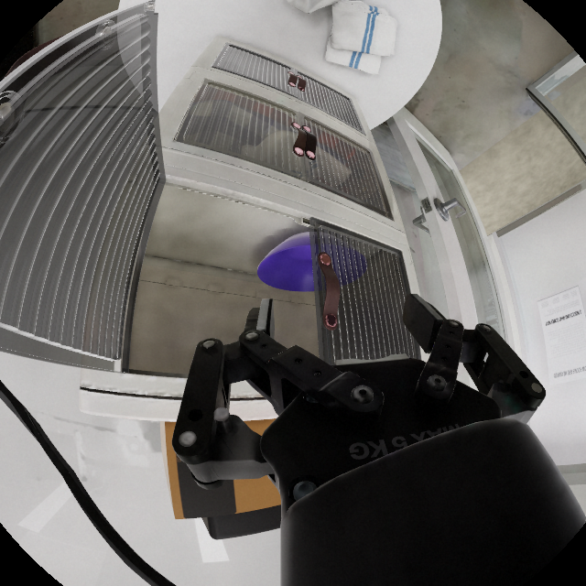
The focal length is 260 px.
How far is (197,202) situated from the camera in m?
0.340

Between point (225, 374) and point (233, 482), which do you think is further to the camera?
point (233, 482)

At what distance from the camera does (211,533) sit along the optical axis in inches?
7.62

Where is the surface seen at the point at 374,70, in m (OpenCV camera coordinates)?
(0.224, -0.615, 0.497)

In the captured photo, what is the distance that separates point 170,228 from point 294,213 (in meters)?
0.221

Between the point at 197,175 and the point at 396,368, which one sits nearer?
the point at 396,368

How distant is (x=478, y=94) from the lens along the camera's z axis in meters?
1.003

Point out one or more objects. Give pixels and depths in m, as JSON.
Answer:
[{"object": "office door", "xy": [428, 156], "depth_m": 1.074}, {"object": "cabinet tier", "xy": [255, 117], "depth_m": 0.352}, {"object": "stacked white cabinet", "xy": [318, 99], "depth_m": 0.499}, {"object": "white towel", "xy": [364, 36], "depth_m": 0.396}]

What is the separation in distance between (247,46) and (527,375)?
807 mm

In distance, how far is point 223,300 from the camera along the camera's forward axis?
1.739ft

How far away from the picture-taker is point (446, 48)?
769mm

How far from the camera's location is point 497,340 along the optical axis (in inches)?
3.74

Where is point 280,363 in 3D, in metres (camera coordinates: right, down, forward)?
(-0.004, 0.024, 0.086)

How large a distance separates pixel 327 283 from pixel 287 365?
0.205m

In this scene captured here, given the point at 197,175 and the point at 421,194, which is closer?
the point at 197,175

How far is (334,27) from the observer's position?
376mm

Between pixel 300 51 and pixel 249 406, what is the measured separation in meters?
0.809

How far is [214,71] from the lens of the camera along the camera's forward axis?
0.339 metres
